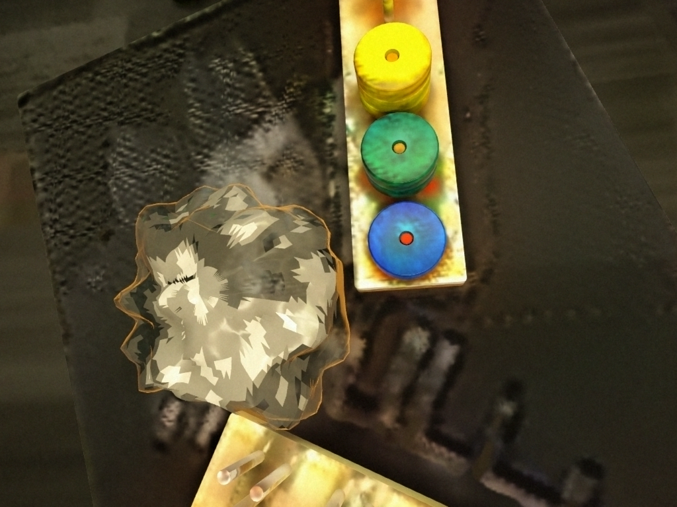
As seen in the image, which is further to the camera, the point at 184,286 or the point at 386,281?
the point at 386,281

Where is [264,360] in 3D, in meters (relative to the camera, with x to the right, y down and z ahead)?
(-0.031, 0.045, 0.209)

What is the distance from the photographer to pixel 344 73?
264mm

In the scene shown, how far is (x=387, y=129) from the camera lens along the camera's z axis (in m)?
0.231

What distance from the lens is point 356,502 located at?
0.707ft

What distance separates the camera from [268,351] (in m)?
0.209

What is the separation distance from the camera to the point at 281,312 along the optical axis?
0.695 ft

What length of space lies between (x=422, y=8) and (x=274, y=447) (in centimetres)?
23.7

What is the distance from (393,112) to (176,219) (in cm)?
11.9

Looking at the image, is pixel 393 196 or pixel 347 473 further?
pixel 393 196

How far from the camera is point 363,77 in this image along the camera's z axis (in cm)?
22.7

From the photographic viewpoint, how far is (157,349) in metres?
0.223

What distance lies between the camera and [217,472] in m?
0.227

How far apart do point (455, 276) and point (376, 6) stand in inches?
6.11

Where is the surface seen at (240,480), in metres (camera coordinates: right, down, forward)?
(-0.044, 0.104, 0.225)

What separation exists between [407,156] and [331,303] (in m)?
0.076
